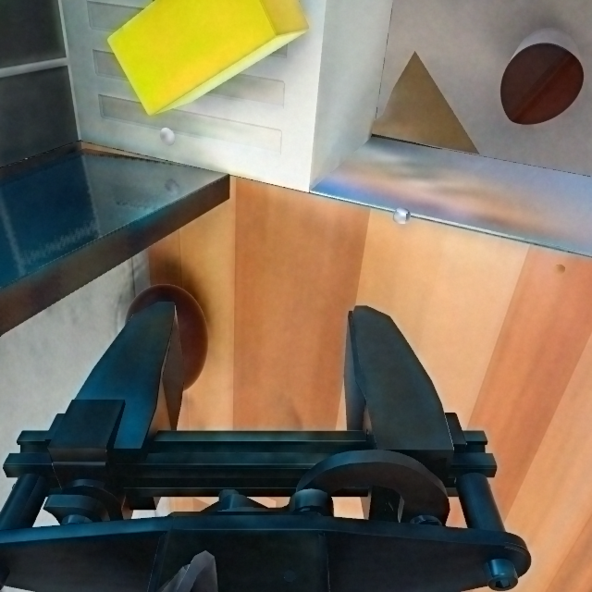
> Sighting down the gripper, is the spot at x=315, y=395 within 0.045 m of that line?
No
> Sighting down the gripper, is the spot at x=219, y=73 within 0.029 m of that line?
No
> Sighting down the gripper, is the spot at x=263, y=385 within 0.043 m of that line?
No
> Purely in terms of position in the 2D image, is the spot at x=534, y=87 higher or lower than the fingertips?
In the 2D image, the spot at x=534, y=87 appears higher than the fingertips.
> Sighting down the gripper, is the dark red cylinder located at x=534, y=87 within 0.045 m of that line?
No
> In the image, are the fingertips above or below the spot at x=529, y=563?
In the image, the fingertips are above the spot at x=529, y=563.
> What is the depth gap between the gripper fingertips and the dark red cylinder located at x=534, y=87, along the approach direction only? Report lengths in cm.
7 cm in the pointing direction.
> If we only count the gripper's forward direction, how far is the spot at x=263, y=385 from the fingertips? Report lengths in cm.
About 9 cm.
